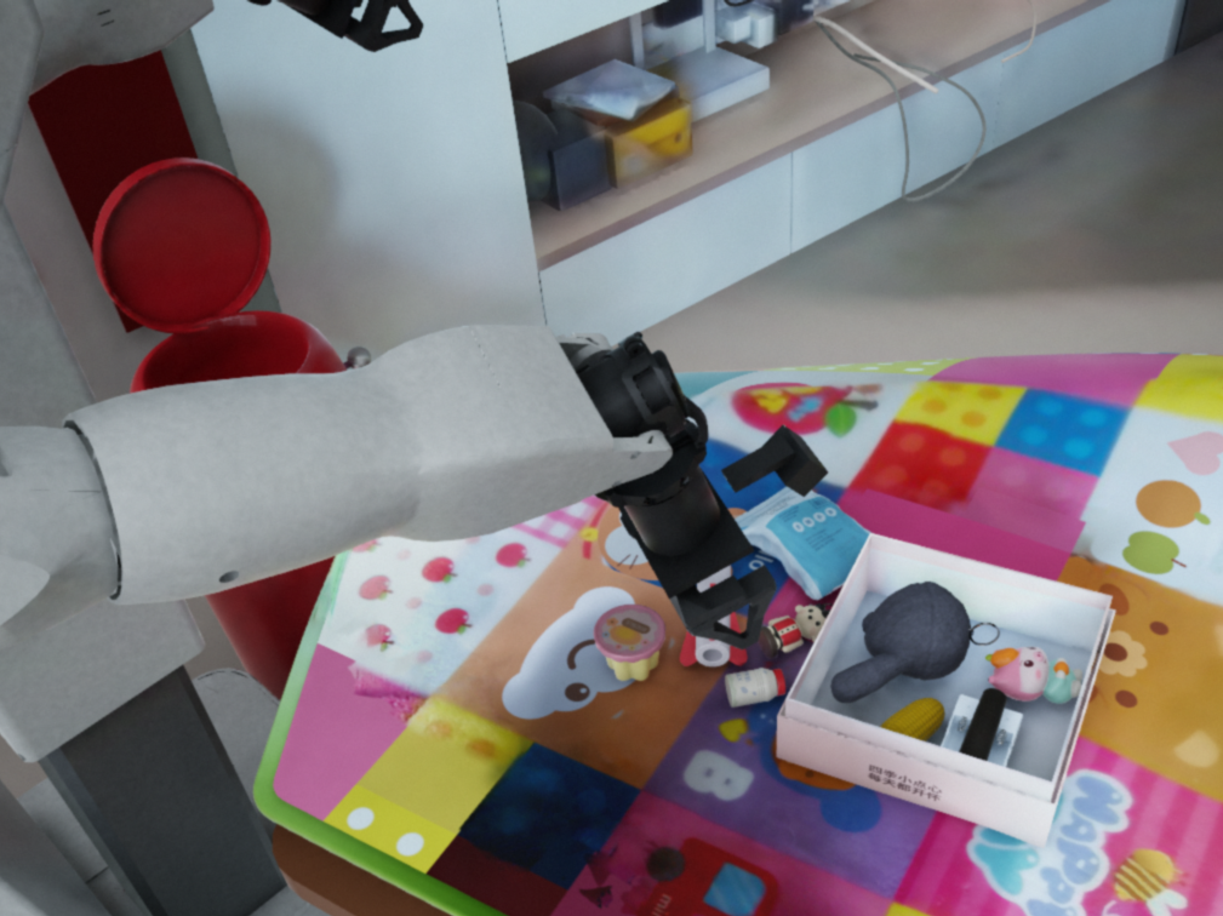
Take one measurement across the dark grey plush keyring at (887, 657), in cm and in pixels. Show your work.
Real size ≈ 12.7 cm
Opposite edges: (833, 696), (963, 603)
Apparent size = √((963 − 833)² + (696 − 603)²) = 160 px
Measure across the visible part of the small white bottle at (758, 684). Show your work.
Real size ≈ 4.9 cm
Opposite edges: (726, 691), (785, 680)
Apparent size = √((785 − 726)² + (691 − 680)²) = 60 px
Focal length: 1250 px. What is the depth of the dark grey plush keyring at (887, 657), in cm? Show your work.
Depth = focal length × real size ÷ apparent size = 1250 × 12.7 ÷ 160 = 99.2 cm
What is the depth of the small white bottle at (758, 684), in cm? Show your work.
Depth = focal length × real size ÷ apparent size = 1250 × 4.9 ÷ 60 = 102.1 cm
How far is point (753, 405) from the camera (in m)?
1.250
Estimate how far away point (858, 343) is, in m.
2.194
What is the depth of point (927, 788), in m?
0.891
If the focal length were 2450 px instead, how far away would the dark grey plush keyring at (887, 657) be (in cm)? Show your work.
Depth = focal length × real size ÷ apparent size = 2450 × 12.7 ÷ 160 = 194.5 cm
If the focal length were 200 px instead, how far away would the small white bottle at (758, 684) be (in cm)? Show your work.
Depth = focal length × real size ÷ apparent size = 200 × 4.9 ÷ 60 = 16.3 cm
